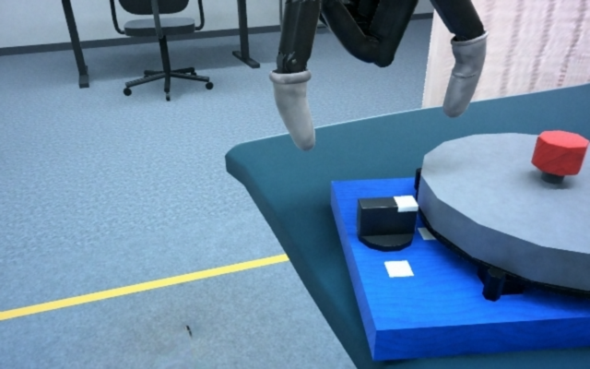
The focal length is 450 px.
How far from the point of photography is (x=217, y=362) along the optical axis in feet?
3.73

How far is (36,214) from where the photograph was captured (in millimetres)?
1794

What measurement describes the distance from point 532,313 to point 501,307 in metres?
0.01

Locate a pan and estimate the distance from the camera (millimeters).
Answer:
[451, 246], 258 millimeters

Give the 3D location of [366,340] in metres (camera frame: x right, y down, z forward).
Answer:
(0.040, 0.087, 0.249)

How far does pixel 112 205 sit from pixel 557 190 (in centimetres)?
183.0

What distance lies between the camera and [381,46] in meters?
0.26

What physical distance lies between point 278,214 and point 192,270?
116.8 centimetres

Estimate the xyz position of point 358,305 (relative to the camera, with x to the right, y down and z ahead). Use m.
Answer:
(0.038, 0.073, 0.270)

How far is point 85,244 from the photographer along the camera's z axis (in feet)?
5.25

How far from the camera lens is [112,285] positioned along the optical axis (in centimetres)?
140.5

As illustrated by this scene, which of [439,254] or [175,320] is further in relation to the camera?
[175,320]

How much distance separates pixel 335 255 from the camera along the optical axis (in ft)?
1.02

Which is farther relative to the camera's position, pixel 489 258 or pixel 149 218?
pixel 149 218

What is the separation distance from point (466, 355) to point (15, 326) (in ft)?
4.55

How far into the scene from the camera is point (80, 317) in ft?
4.21

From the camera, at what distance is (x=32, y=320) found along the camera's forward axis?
50.26 inches

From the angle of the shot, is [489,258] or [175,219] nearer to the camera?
[489,258]
